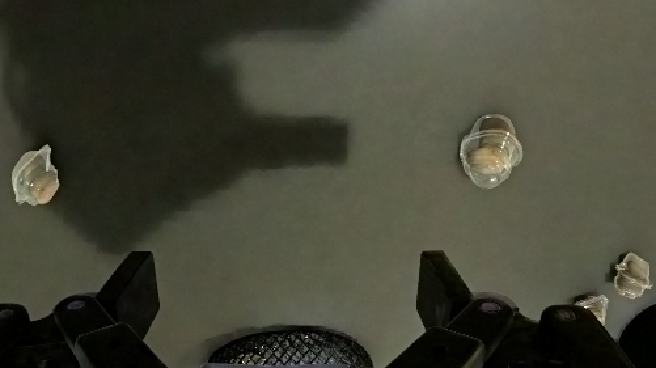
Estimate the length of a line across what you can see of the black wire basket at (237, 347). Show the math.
Actual size ≈ 13.1 cm
Edge pixels: (226, 343), (367, 353)
Size in the image = √((367 - 226)² + (353 - 343)²) = 141 px
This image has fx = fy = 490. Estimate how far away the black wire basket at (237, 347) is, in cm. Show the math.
Depth = focal length × actual size / size in the image = 490 × 13.1 / 141 = 45.5 cm
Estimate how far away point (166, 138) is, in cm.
32.8
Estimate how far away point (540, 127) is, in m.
0.322
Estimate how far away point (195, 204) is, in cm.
35.8
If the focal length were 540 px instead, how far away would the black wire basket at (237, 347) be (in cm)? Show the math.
Depth = focal length × actual size / size in the image = 540 × 13.1 / 141 = 50.2 cm
